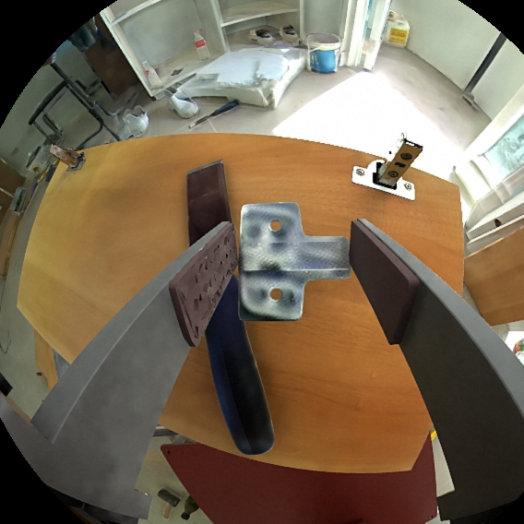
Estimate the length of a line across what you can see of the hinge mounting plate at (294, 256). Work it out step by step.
Physical size ~ 5.5 cm
Opposite edges: (294, 203), (294, 321)
Size in pixels = 321 - 203 = 118 px
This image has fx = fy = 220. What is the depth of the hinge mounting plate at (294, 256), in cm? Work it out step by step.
Depth = focal length * physical size / size in pixels = 220 * 5.5 / 118 = 10.3 cm
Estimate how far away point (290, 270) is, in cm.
9.7
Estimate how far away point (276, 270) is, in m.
0.10
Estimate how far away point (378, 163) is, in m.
0.18
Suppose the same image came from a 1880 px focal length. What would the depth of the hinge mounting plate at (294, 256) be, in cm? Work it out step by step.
Depth = focal length * physical size / size in pixels = 1880 * 5.5 / 118 = 87.6 cm
